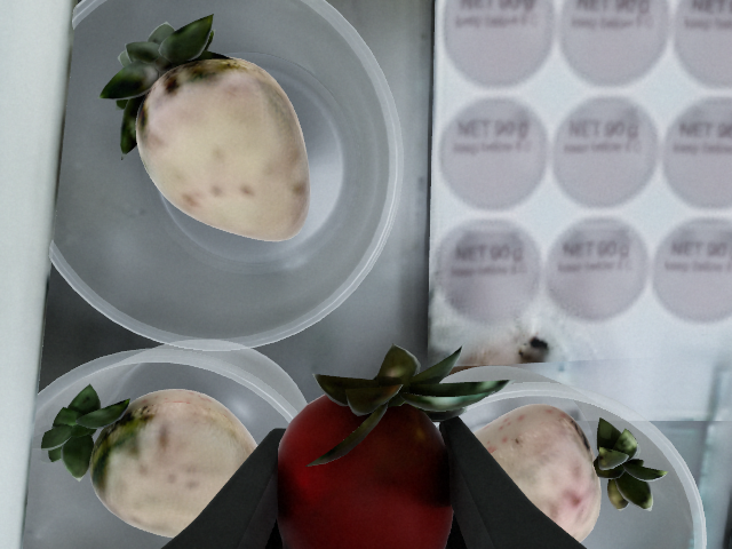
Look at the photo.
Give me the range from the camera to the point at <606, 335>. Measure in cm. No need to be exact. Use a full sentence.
The point at <606, 335> has a depth from the camera of 22 centimetres.
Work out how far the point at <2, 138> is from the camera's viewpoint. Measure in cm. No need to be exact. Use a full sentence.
The camera is separated from the point at <2, 138> by 15 centimetres.
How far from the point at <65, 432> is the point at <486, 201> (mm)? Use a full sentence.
The distance from the point at <486, 201> to the point at <65, 432> is 153 millimetres.
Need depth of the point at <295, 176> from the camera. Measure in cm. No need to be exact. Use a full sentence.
The point at <295, 176> sits 18 centimetres from the camera.
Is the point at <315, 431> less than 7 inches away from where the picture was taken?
yes
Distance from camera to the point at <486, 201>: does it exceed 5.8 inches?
yes
